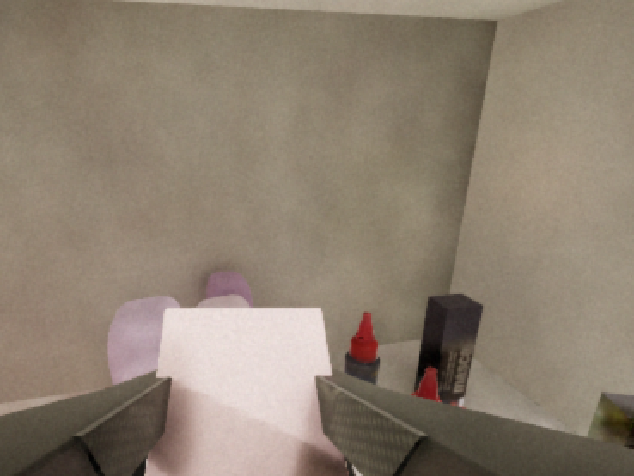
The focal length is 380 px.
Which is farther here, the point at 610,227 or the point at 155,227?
the point at 610,227

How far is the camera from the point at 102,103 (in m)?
0.275

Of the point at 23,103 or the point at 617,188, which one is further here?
the point at 617,188

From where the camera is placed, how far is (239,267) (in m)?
0.367

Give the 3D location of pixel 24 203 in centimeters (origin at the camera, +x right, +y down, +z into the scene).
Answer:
(-24.7, -3.0, 26.6)

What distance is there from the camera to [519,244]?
1.344 feet

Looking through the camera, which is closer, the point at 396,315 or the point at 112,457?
the point at 112,457

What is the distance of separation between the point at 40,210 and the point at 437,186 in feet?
1.285

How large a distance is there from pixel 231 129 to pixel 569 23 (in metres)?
0.284

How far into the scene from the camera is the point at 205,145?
320 millimetres

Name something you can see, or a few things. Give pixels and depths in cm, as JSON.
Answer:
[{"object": "pink box", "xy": [272, 418], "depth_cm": 6.9}]

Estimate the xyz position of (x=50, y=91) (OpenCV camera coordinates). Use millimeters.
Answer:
(-212, -116, 256)

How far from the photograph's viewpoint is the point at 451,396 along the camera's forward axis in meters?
0.366

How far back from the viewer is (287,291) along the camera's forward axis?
1.308 ft

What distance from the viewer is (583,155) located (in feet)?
1.168

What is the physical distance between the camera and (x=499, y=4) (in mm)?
357

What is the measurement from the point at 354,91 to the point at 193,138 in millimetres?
158

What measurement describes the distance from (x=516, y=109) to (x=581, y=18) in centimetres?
7.6
